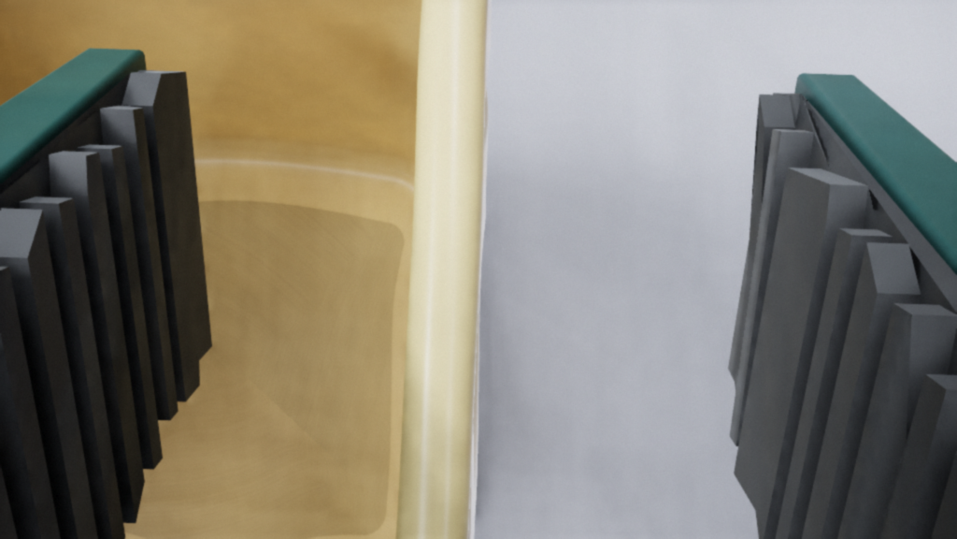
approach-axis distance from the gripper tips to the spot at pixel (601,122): 110 mm
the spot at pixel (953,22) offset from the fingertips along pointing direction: 123 mm
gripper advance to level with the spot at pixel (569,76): 116 mm
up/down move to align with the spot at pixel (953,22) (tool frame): down by 15 mm
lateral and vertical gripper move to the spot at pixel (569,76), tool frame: right by 14 mm / down by 23 mm
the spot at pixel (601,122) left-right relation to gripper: right
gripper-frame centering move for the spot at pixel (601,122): right by 20 mm / down by 30 mm
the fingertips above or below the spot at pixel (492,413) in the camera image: above
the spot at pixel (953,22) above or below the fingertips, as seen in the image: above
